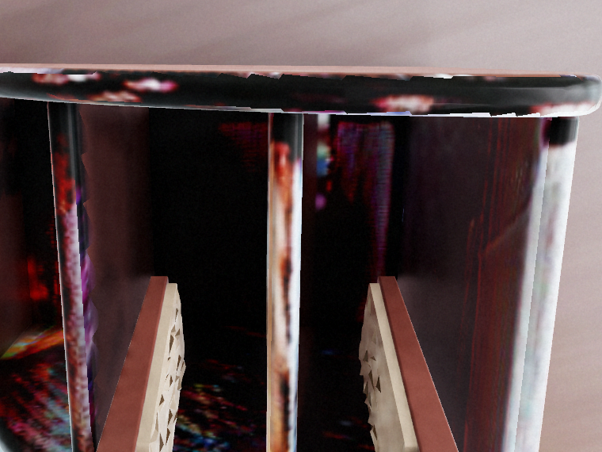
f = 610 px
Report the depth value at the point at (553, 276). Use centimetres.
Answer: 11.2 centimetres
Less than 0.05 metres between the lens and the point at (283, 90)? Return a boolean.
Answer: false
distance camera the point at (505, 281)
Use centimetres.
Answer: 12.5 centimetres
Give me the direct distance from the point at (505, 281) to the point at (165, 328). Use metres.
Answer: 0.068 metres
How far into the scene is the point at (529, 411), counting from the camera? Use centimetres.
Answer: 11.9 centimetres
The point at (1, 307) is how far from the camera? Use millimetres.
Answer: 194 millimetres
